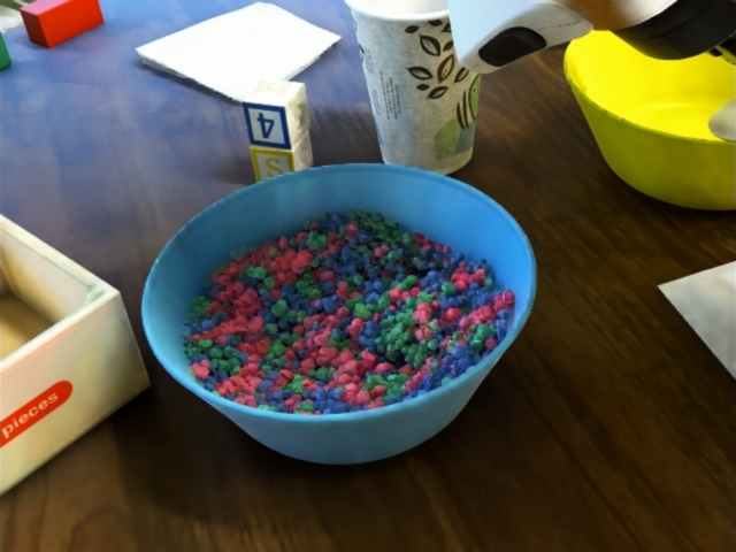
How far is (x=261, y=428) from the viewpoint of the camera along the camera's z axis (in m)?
0.368

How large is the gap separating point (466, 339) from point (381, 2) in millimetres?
269

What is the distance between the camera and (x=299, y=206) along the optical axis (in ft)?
1.570

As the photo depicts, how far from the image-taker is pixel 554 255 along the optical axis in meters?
0.512

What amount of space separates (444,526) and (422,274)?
0.431 ft

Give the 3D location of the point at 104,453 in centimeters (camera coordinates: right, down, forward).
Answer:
(-12.3, 8.3, 43.0)

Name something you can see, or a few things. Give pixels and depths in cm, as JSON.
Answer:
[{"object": "blue bowl", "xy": [380, 436], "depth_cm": 37.0}, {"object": "white paper towel", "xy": [225, 64], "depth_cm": 71.1}]

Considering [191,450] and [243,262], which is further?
[243,262]

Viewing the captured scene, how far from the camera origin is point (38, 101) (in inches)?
27.97

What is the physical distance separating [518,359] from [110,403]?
0.199m

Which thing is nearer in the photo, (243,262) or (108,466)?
(108,466)

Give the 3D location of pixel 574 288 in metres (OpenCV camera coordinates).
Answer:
(0.110, 0.006, 0.490)

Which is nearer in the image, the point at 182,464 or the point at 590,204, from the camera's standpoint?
the point at 182,464

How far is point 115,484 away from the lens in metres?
0.415

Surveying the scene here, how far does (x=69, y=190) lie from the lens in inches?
23.96

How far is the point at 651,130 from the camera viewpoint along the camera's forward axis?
1.568 feet

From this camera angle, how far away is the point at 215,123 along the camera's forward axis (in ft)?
2.165

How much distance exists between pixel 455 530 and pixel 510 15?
216mm
